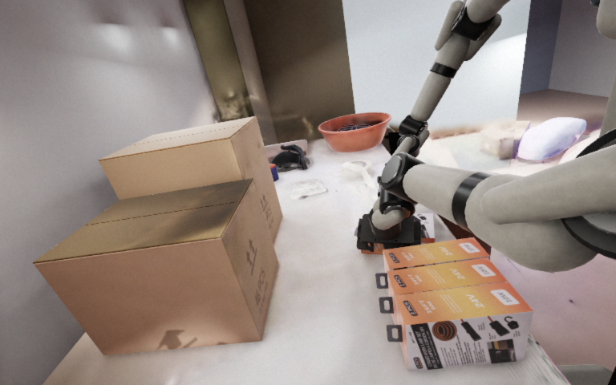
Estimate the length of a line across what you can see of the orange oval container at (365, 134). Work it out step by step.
Real size ≈ 29.9 cm
Edge pixels: (324, 137), (386, 127)
Apparent size = √((386 − 324)² + (137 − 127)²) = 63 px
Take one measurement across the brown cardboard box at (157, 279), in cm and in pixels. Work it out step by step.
Real size ≈ 32.0 cm
Edge pixels: (144, 195), (169, 349)
Apparent size = √((169 − 144)² + (349 − 195)²) = 156 px
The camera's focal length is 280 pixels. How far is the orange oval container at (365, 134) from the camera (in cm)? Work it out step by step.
Distance from the camera = focal length × real size ÷ apparent size = 280 × 29.9 ÷ 63 = 132.9 cm
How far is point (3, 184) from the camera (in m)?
0.532
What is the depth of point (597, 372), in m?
0.819
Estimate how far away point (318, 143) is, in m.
1.628
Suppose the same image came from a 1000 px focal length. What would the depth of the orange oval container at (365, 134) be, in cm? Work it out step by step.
Distance from the camera = focal length × real size ÷ apparent size = 1000 × 29.9 ÷ 63 = 474.6 cm
